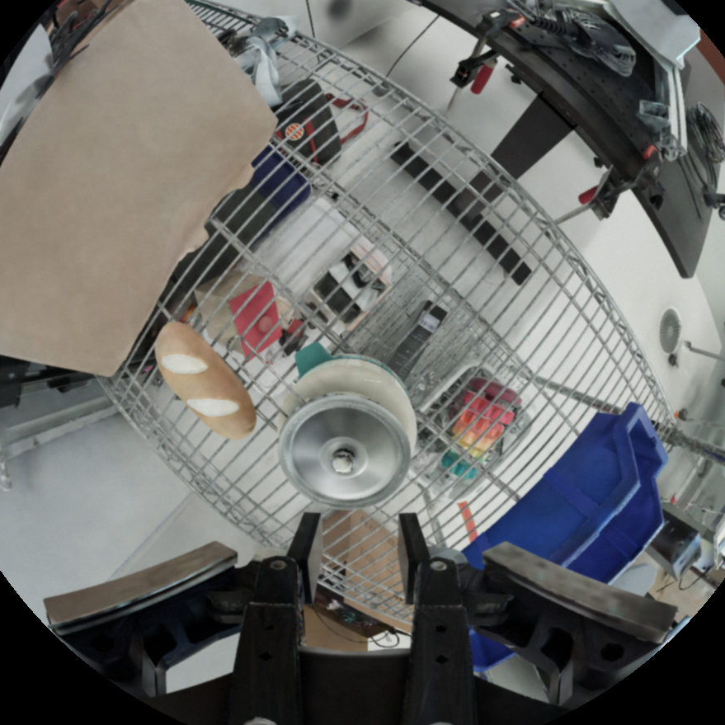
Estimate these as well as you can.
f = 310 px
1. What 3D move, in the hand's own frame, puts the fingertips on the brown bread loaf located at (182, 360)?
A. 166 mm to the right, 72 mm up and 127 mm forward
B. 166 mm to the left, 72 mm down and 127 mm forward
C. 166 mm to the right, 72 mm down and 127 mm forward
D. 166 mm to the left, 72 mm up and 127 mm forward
D
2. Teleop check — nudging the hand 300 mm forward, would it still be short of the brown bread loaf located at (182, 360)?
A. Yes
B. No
B
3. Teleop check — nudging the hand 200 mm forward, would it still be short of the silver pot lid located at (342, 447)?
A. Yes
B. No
B
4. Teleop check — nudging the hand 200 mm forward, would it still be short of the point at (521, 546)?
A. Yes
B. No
B
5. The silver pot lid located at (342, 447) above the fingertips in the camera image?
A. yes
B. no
A
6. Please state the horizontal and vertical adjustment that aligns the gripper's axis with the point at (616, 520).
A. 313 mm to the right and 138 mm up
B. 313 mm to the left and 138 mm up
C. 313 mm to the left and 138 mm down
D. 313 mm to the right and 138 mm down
D
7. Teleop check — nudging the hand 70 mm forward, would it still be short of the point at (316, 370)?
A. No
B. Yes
B
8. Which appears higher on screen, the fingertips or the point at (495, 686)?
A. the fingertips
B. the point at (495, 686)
A
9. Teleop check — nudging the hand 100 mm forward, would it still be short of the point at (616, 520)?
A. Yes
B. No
A
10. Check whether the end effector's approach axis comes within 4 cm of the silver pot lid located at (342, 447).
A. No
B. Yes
B
